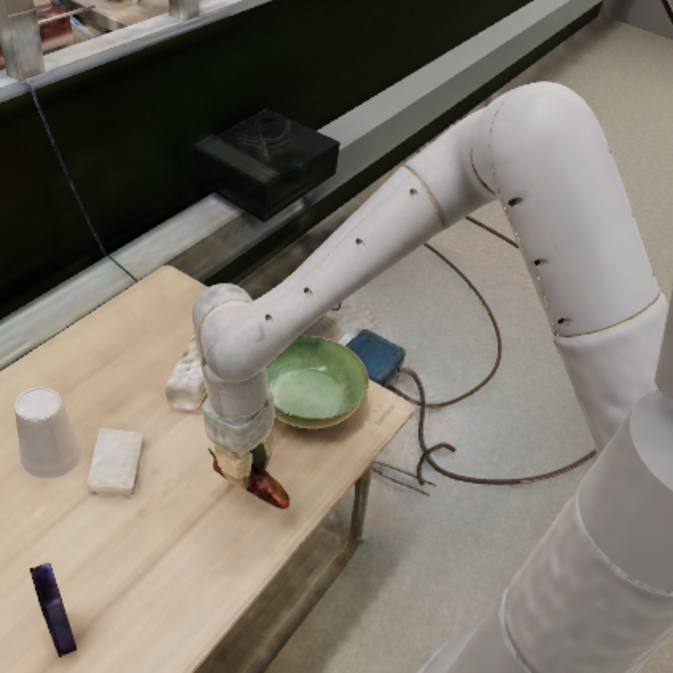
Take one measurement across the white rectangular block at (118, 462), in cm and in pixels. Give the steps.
True span ≈ 7.4 cm
Endpoints: (92, 457), (139, 466)
Apparent span = √((139 − 92)² + (466 − 457)²) = 48 px
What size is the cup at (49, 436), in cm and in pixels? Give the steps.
True span ≈ 14.6 cm
Endpoints: (45, 386), (53, 480)
Apparent span = √((53 − 45)² + (480 − 386)²) = 94 px
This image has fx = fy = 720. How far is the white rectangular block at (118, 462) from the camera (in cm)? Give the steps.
Distance from the camera = focal length × true span / apparent span = 720 × 7.4 / 48 = 111.0 cm
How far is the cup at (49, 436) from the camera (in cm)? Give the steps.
Distance from the camera = focal length × true span / apparent span = 720 × 14.6 / 94 = 111.8 cm
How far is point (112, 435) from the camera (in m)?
1.138
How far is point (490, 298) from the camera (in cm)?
227.4
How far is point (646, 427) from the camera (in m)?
0.561
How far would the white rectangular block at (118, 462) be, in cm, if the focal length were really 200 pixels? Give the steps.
Distance from the camera = focal length × true span / apparent span = 200 × 7.4 / 48 = 30.8 cm
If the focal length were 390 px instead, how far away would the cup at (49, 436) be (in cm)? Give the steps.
Distance from the camera = focal length × true span / apparent span = 390 × 14.6 / 94 = 60.6 cm
